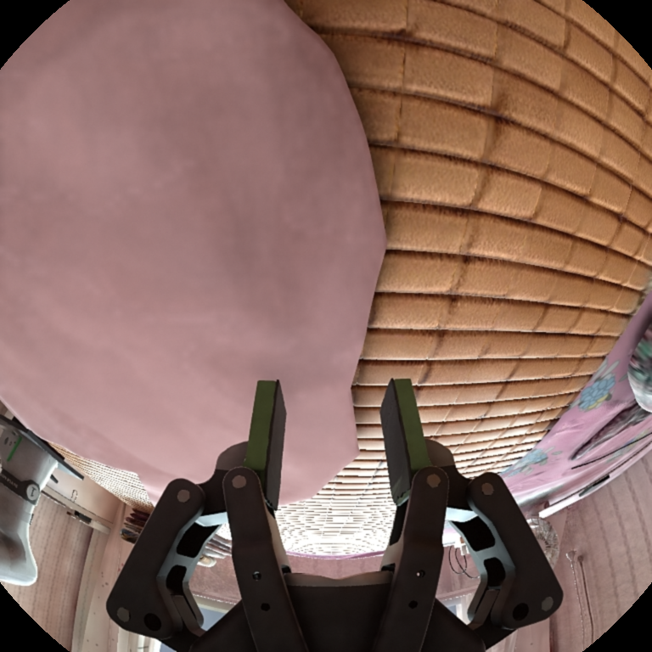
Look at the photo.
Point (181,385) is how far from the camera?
6.3 inches

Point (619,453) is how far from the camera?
14.6 inches

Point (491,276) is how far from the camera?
4.8 inches

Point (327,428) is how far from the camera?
6.6 inches

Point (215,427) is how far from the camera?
7.4 inches

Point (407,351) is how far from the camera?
6.0 inches

